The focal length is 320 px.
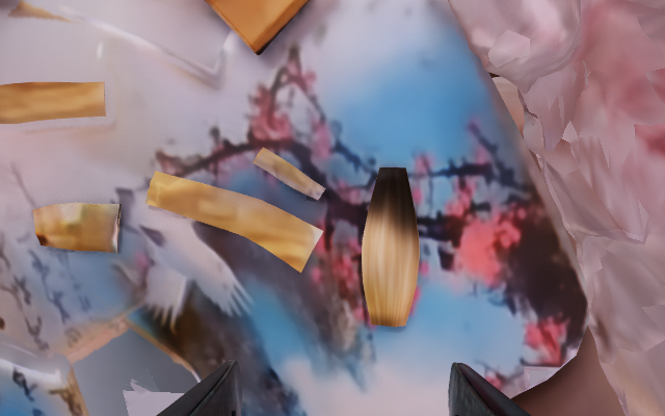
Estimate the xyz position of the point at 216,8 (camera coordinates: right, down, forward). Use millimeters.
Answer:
(-63, -108, 174)

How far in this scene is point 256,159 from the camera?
185 millimetres

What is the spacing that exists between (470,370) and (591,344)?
18.2 cm

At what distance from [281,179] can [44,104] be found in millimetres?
148

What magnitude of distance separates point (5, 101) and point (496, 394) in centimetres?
28.0

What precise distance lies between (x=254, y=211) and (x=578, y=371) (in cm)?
22.8

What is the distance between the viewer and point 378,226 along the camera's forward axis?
0.184 meters

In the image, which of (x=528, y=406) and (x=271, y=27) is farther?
(x=528, y=406)

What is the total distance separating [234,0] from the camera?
173 mm

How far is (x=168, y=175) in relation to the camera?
0.188 m

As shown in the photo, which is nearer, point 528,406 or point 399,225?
point 399,225

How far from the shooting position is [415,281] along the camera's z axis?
18.6 cm

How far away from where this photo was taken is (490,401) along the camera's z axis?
0.068 meters

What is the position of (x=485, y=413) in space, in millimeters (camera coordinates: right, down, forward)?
(31, 41, 64)

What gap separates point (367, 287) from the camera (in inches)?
7.36

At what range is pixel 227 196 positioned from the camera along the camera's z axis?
0.618 ft
